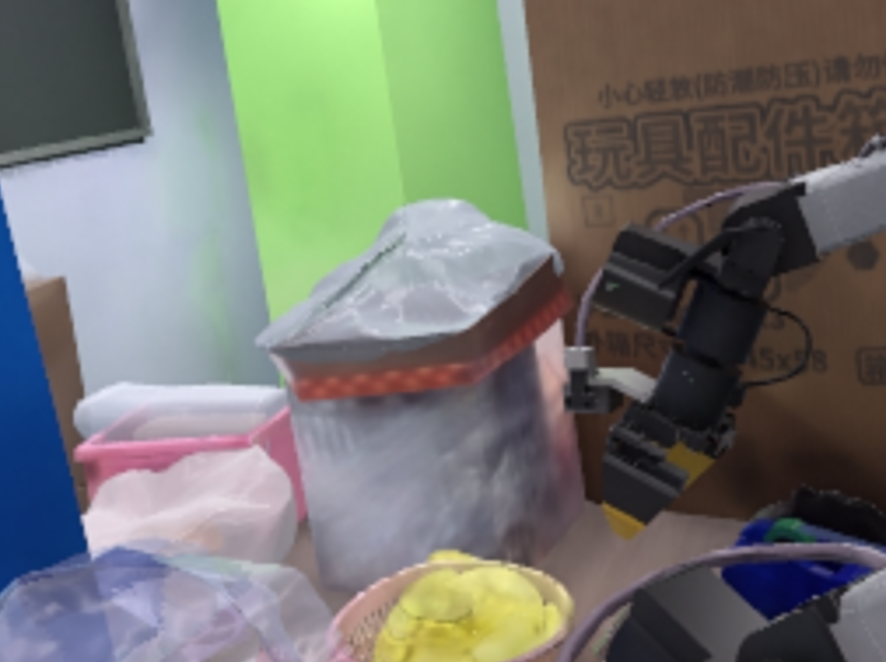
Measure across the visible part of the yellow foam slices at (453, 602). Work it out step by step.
True span ≈ 11.3 cm
Edge pixels: (400, 602), (525, 602)
Apparent span = 525 - 400 = 125 px
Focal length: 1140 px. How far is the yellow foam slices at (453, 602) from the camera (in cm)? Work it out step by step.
Distance from the camera = focal length · true span / apparent span = 1140 · 11.3 / 125 = 103.1 cm
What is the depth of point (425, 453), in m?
1.137
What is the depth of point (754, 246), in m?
0.824
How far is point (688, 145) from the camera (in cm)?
120.6
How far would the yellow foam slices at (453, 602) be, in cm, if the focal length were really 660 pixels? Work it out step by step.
Distance from the camera = focal length · true span / apparent span = 660 · 11.3 / 125 = 59.7 cm
